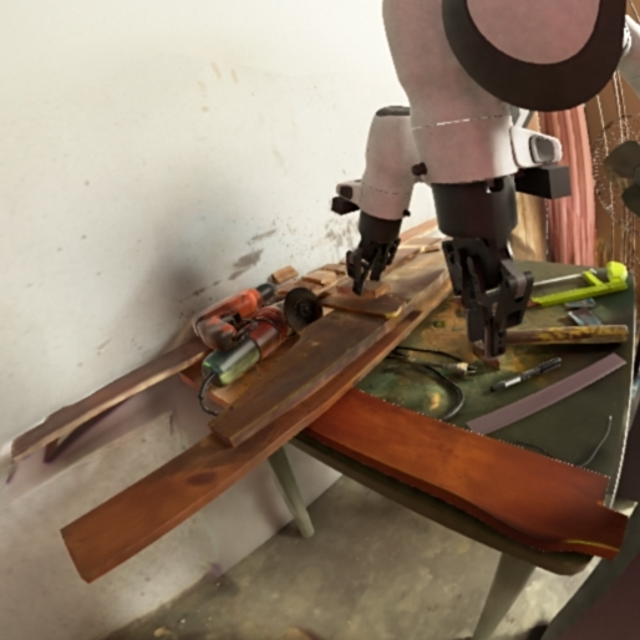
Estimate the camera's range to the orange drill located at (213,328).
68.0 cm.
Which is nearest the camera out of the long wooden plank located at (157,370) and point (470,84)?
Point (470,84).
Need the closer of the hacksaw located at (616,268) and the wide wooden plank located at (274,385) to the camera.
The wide wooden plank.
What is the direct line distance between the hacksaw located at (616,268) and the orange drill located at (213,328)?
92.8 cm.
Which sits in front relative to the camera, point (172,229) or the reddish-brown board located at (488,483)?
The reddish-brown board located at (488,483).
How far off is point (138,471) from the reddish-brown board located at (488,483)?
72.9 cm.
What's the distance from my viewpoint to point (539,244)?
175.7 cm.
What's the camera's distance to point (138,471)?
74.2 cm.
